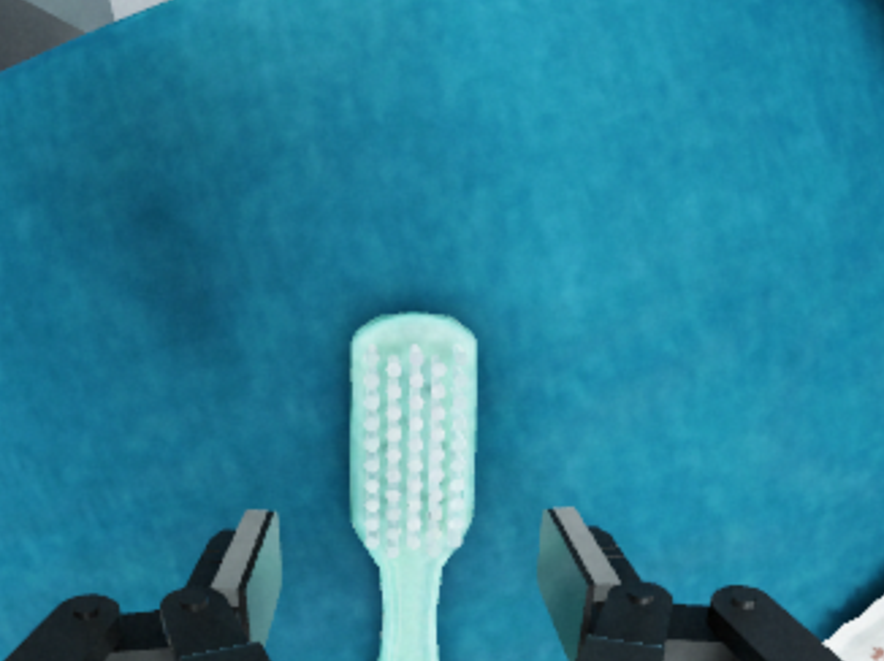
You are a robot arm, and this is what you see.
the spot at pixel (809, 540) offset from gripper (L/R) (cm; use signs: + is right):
15.1
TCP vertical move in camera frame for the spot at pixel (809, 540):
down
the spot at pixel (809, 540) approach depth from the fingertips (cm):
5.1
